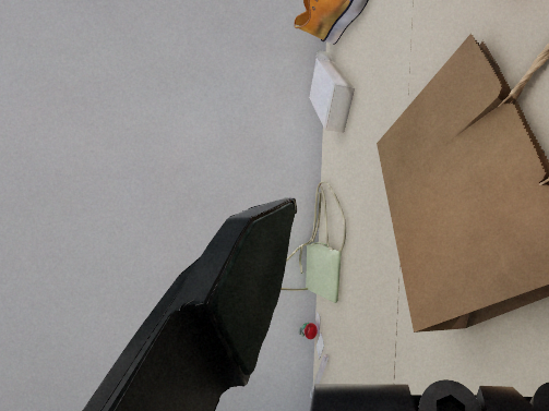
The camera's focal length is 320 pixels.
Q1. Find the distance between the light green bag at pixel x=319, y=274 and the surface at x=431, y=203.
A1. around 46.5 cm

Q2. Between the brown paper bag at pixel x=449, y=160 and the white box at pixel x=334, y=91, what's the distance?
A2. around 36.6 cm

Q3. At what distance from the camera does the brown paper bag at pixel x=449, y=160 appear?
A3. around 24.2 cm

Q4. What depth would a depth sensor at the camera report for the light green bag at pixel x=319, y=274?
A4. around 69.1 cm

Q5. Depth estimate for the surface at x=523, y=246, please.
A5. around 16.8 cm

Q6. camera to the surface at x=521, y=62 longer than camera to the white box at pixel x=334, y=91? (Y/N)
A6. N

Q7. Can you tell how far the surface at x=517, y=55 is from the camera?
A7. around 20.8 cm

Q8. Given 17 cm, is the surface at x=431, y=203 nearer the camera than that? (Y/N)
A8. N

